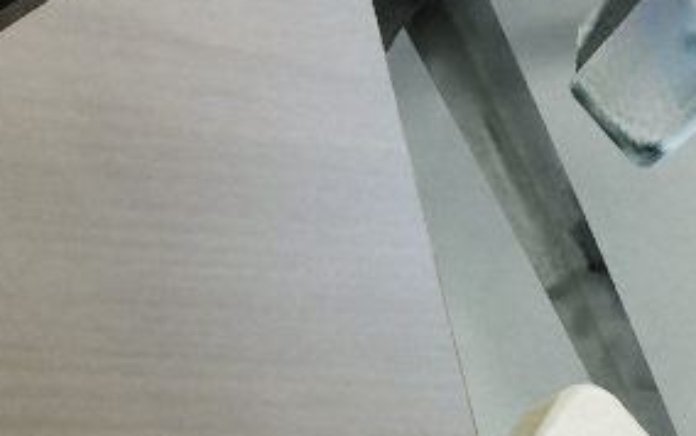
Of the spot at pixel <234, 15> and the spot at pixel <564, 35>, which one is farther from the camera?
spot at pixel <564, 35>

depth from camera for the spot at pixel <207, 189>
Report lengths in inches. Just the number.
19.0

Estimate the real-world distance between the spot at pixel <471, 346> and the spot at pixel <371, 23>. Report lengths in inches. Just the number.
41.8

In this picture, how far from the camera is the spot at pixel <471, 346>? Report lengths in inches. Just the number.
62.3

